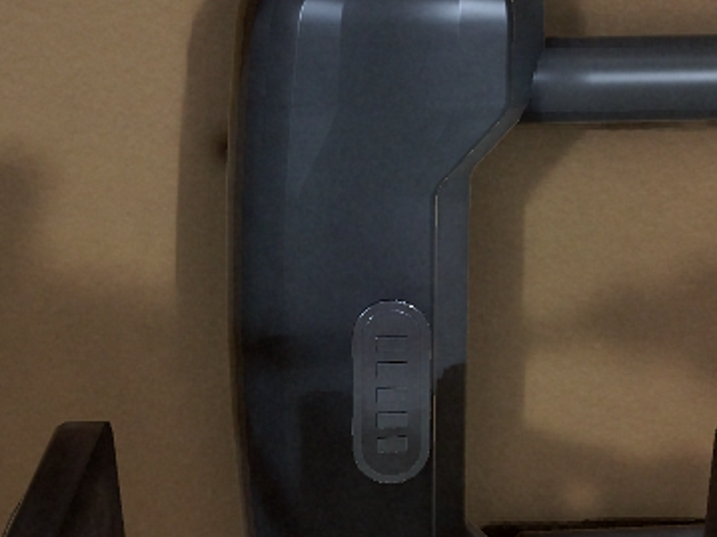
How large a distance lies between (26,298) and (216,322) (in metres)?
0.04

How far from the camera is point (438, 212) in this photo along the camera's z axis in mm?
215

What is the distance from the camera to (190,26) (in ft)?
0.77

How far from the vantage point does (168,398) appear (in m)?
0.26

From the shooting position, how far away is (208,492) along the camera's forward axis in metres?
0.27

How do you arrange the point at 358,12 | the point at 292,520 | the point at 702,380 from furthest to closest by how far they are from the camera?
the point at 702,380, the point at 292,520, the point at 358,12

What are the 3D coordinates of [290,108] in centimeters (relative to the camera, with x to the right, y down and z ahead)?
(-1.1, -2.5, 20.4)

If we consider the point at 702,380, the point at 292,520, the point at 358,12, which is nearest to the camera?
the point at 358,12

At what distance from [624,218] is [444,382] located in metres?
0.05

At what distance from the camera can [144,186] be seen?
9.63 inches

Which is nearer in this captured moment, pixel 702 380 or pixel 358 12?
pixel 358 12

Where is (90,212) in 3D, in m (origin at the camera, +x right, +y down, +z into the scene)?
(-0.050, -0.010, 0.247)

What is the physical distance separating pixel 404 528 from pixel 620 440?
5.4 cm

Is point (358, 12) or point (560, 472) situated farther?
point (560, 472)

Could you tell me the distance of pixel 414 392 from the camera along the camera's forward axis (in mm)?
216

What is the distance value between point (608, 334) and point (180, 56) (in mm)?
96

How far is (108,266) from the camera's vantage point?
0.822ft

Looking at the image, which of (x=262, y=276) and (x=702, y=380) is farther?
(x=702, y=380)

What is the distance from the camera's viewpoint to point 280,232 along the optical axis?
0.690 feet

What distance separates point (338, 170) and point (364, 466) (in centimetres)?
5.1

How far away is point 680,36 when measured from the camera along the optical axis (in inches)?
8.63

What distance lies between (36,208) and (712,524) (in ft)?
0.46

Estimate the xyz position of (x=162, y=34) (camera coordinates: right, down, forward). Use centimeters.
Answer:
(-3.5, -4.1, 23.4)
